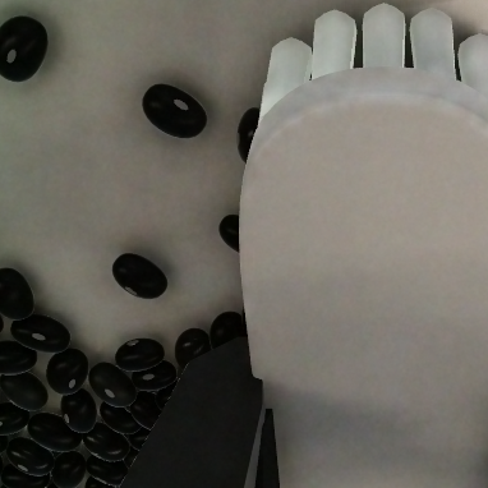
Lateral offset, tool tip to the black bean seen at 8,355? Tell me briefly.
Estimate: 6.2 cm left.
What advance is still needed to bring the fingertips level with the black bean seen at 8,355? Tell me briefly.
Roughly 1.7 cm ahead of the tips.
